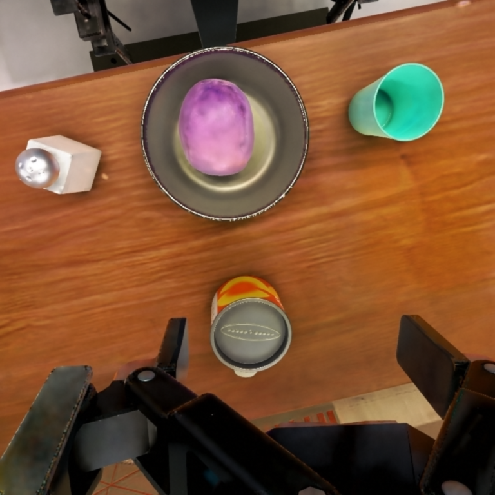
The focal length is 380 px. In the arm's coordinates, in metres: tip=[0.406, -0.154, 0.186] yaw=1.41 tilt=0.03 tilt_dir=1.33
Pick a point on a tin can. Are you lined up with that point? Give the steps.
Tin can: pixel (246, 282)
Going straight down, the gripper lands at: (251, 232)
Gap right in the image ≈ -0.007 m
Gap up in the image ≈ -0.041 m
Image right, in the arm's axes = (cos(yaw), sin(yaw)) = (cos(1.41), sin(1.41)) = (0.160, 0.987)
Image up, in the arm's axes = (-sin(yaw), cos(yaw)) = (-0.987, 0.160)
Move = gap right · image right + gap up · image up = -0.007 · (0.160, 0.987) + (-0.041) · (-0.987, 0.160) = (0.039, -0.013) m
New position = tip + move = (0.406, -0.154) + (0.039, -0.013) = (0.445, -0.167) m
Length of the move = √(0.039² + (-0.013)²) = 0.041 m
Lined up (within 0.02 m)? 0.041 ≥ 0.02, so no
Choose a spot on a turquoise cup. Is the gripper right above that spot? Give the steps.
Turquoise cup: pixel (391, 115)
Going straight down, the gripper lands at: (251, 232)
Gap right in the image ≈ 0.117 m
Gap up in the image ≈ 0.100 m
Image right, in the arm's axes = (cos(yaw), sin(yaw)) = (cos(1.41), sin(1.41)) = (0.160, 0.987)
Image up, in the arm's axes = (-sin(yaw), cos(yaw)) = (-0.987, 0.160)
Move = gap right · image right + gap up · image up = 0.117 · (0.160, 0.987) + 0.100 · (-0.987, 0.160) = (-0.080, 0.131) m
New position = tip + move = (0.406, -0.154) + (-0.080, 0.131) = (0.326, -0.023) m
Length of the move = √((-0.080)² + 0.131²) = 0.153 m
Lined up (within 0.02 m)? 0.153 ≥ 0.02, so no
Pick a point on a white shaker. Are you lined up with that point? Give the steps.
White shaker: pixel (39, 162)
Going straight down, the gripper lands at: (251, 232)
Gap right in the image ≈ -0.141 m
Gap up in the image ≈ 0.063 m
Image right, in the arm's axes = (cos(yaw), sin(yaw)) = (cos(1.41), sin(1.41)) = (0.160, 0.987)
Image up, in the arm's axes = (-sin(yaw), cos(yaw)) = (-0.987, 0.160)
Move = gap right · image right + gap up · image up = -0.141 · (0.160, 0.987) + 0.063 · (-0.987, 0.160) = (-0.085, -0.129) m
New position = tip + move = (0.406, -0.154) + (-0.085, -0.129) = (0.321, -0.283) m
Length of the move = √((-0.085)² + (-0.129)²) = 0.154 m
Lined up (within 0.02 m)? 0.154 ≥ 0.02, so no
